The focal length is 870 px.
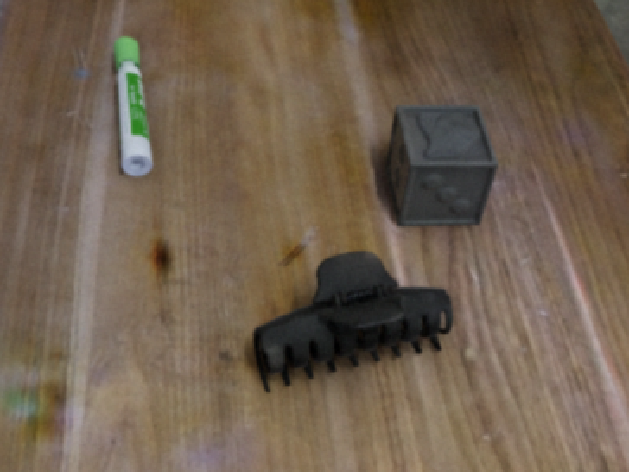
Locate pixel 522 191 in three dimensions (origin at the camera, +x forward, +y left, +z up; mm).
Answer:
(566, -138, 30)

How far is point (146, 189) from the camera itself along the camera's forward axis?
0.542m

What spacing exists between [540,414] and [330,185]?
197 millimetres

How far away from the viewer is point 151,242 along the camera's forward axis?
1.685 feet

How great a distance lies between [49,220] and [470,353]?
0.254 m

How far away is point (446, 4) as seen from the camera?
708 millimetres

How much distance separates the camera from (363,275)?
445mm

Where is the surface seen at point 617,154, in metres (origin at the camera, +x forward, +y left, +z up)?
(0.598, -0.214, 0.057)

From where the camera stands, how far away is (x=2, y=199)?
528mm

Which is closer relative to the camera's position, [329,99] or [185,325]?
[185,325]

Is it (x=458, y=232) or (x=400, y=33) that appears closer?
(x=458, y=232)

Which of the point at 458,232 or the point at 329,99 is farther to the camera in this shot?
the point at 329,99

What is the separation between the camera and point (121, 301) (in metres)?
0.484

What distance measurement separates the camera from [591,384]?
0.466m

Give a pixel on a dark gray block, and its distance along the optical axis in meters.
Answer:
[431,161], 0.499 meters

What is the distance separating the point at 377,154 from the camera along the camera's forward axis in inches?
22.80

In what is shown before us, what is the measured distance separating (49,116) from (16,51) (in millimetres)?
75

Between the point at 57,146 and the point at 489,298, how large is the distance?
0.285 metres
